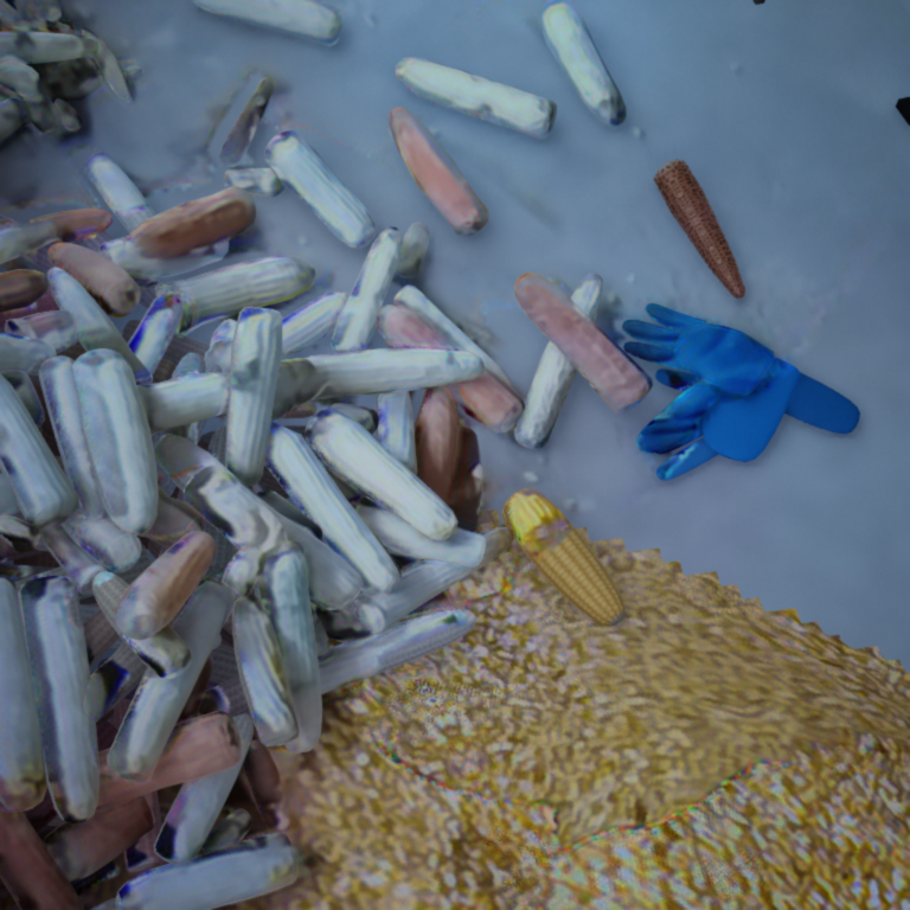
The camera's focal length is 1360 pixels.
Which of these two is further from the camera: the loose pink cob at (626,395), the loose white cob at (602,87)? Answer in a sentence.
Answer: Of the two, the loose pink cob at (626,395) and the loose white cob at (602,87), the farther is the loose white cob.
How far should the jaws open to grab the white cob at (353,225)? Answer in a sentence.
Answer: To grasp the white cob at (353,225), the gripper must open about 0.04 m.
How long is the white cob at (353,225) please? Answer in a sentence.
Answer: Along its longest axis, the white cob at (353,225) measures 0.16 m.
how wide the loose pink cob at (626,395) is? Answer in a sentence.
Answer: The loose pink cob at (626,395) has a width of 0.04 m.
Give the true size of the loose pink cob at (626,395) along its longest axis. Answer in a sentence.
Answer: The maximum extent of the loose pink cob at (626,395) is roughly 0.17 m.
